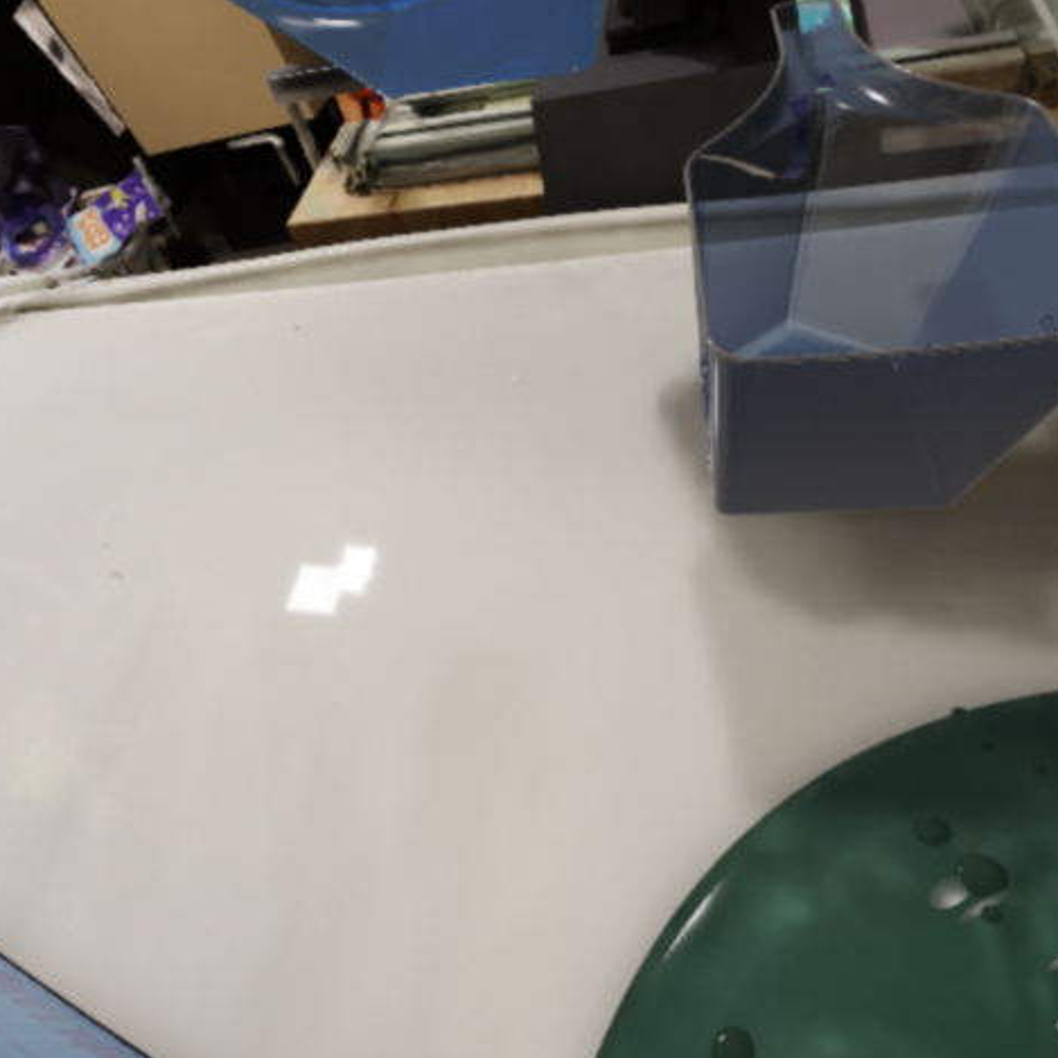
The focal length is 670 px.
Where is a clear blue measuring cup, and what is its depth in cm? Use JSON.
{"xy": [849, 262], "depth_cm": 17.4}
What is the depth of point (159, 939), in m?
0.147
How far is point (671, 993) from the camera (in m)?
0.115
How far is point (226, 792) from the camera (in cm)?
16.2
